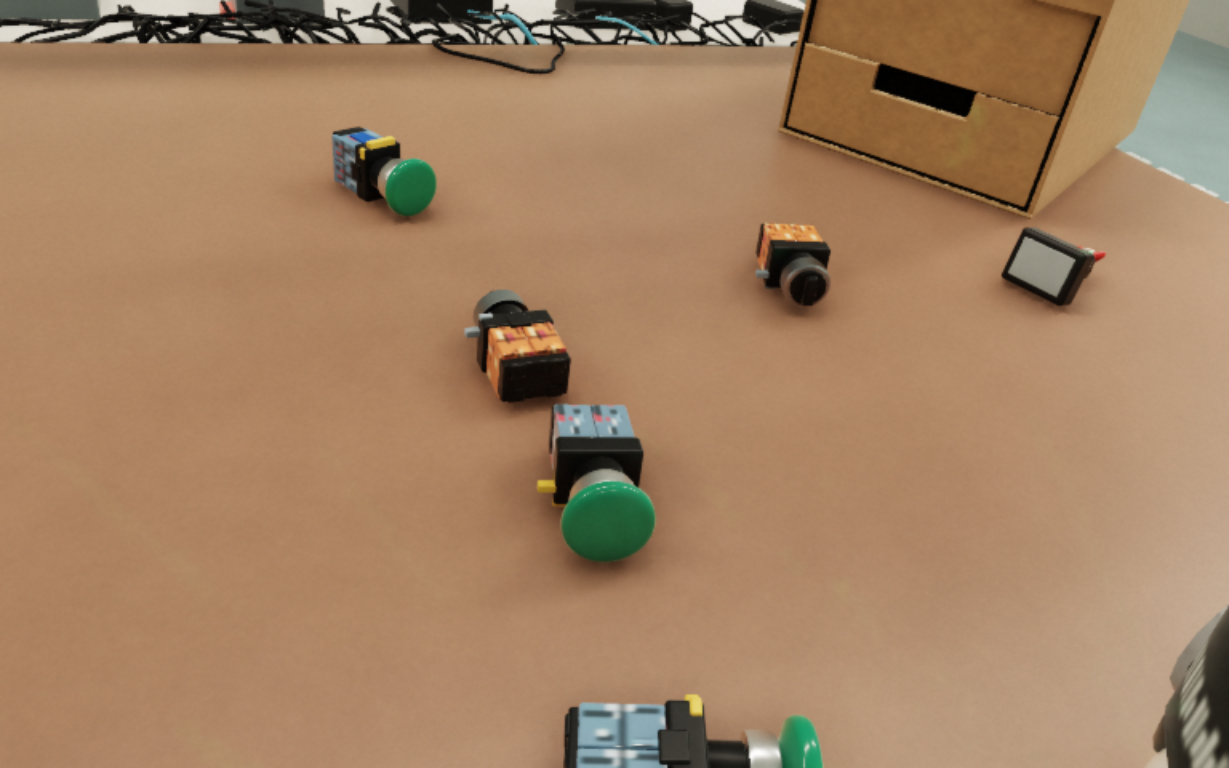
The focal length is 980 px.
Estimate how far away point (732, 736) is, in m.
0.355
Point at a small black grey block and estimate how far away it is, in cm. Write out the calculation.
Pixel: (1053, 277)
Opposite edges: (1014, 246), (1083, 280)
Span in the image = √((1083 − 1014)² + (280 − 246)²) = 77 px
Actual span ≈ 5.1 cm
Depth = focal length × actual span / span in the image = 980 × 5.1 / 77 = 64.9 cm
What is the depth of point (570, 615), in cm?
39.4
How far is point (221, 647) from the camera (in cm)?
36.1
